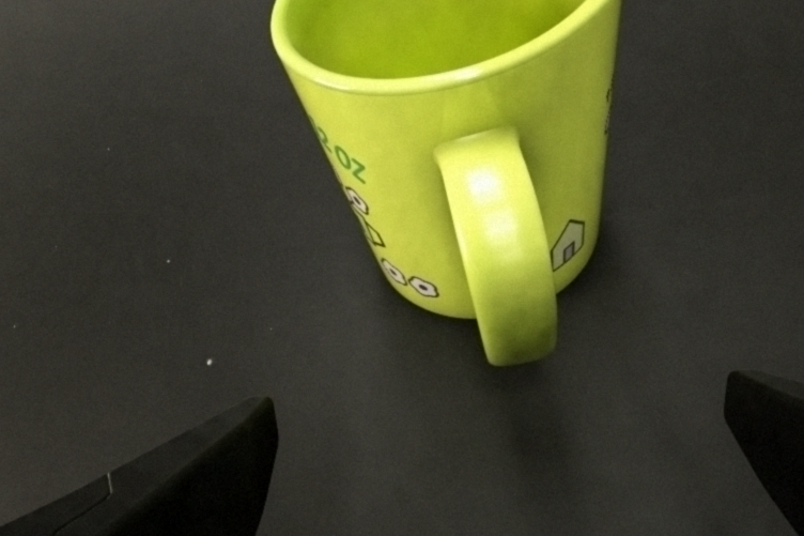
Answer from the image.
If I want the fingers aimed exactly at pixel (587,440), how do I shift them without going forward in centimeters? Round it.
3 cm to the right; 3 cm down
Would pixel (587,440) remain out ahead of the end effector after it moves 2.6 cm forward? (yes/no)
Yes
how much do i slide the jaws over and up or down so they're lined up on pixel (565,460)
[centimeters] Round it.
3 cm to the right; 4 cm down
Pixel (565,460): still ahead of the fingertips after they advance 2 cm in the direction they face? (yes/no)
Yes
